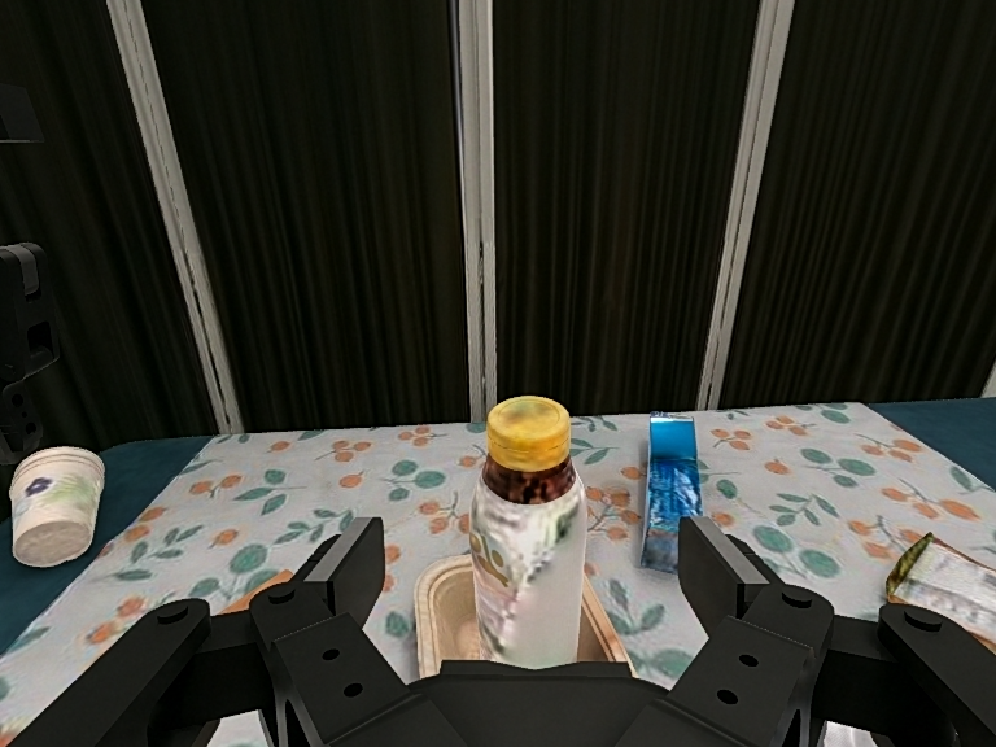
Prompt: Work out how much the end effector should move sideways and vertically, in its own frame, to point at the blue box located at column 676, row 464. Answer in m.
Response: right: 0.150, down: 0.080

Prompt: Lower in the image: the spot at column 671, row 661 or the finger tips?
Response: The spot at column 671, row 661

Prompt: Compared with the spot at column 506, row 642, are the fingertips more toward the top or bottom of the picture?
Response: Top

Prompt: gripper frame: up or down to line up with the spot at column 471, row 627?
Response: down

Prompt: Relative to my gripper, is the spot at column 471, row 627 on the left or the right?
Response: left

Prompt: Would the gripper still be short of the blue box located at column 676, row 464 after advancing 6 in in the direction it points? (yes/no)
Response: Yes

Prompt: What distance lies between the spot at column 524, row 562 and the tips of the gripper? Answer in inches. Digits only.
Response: 3.5

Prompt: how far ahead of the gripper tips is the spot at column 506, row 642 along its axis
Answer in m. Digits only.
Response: 0.099

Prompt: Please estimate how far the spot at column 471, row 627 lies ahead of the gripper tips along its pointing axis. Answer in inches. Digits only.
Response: 7.8

